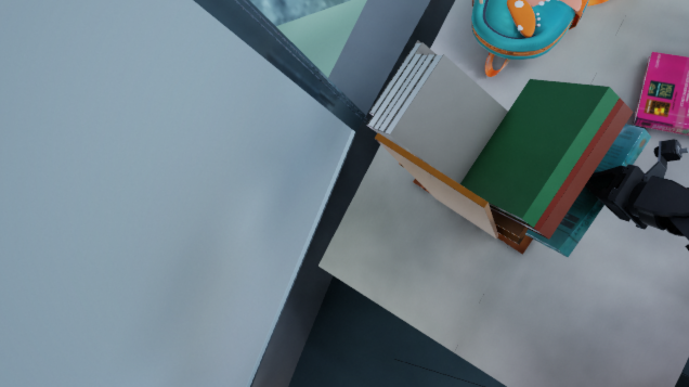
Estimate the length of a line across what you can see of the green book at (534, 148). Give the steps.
Actual span ≈ 23.6 cm
Edges: (495, 208), (578, 83)
Apparent span = √((578 − 495)² + (208 − 83)²) = 150 px
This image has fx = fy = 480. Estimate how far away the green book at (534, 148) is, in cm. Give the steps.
Depth = focal length × actual span ÷ apparent span = 480 × 23.6 ÷ 150 = 75.5 cm
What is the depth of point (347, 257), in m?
1.245
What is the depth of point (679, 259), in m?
1.015
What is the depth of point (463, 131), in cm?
83.7
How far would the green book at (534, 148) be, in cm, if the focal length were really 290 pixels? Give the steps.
Depth = focal length × actual span ÷ apparent span = 290 × 23.6 ÷ 150 = 45.6 cm
